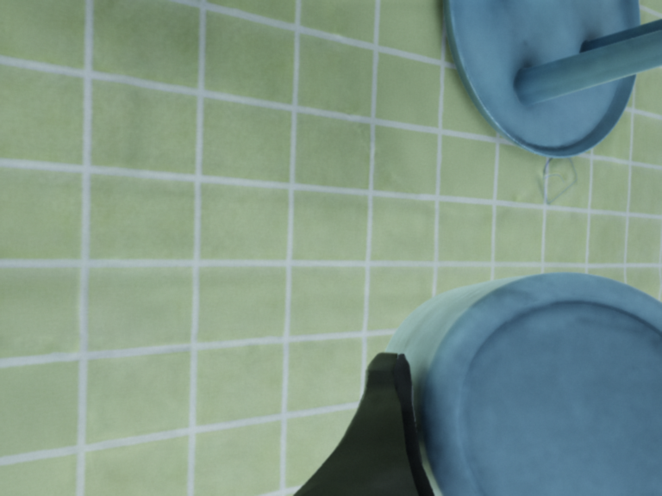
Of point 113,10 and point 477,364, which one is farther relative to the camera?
point 113,10

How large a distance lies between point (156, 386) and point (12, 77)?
0.464 ft

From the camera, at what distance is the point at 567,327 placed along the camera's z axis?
0.318 ft

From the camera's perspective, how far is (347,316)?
0.916ft

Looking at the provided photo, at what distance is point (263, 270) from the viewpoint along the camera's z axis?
255 millimetres

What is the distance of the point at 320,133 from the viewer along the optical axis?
266 mm

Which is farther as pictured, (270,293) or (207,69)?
(270,293)

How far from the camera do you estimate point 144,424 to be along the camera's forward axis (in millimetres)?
230

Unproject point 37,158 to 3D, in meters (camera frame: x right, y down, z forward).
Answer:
(-0.118, -0.036, 0.206)

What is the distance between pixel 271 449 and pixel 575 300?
20.4cm

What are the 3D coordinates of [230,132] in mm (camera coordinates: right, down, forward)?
(-48, -55, 243)

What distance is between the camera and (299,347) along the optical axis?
266mm

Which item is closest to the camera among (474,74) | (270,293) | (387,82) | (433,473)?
(433,473)

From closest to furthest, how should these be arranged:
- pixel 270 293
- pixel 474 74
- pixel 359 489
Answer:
pixel 359 489, pixel 270 293, pixel 474 74

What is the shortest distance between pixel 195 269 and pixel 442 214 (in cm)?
15.1

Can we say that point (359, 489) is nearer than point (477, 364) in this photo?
Yes

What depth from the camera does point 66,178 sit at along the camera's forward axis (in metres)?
0.212

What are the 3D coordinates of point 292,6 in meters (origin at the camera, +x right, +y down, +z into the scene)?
(-0.019, -0.121, 0.255)

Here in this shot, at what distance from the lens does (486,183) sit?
0.324 metres

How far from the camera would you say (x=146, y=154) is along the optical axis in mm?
225

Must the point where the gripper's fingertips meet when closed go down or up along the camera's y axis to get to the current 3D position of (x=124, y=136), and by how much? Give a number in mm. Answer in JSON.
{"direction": "up", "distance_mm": 79}

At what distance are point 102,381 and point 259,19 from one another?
18.3 cm

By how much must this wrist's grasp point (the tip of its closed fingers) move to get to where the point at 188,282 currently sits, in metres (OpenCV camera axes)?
(-0.114, -0.015, 0.123)

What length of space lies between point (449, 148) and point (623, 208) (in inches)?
7.06

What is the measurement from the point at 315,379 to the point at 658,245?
320 mm

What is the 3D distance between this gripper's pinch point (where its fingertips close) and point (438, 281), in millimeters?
195

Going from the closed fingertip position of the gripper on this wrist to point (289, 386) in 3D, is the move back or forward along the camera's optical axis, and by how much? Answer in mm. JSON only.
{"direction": "forward", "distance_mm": 151}
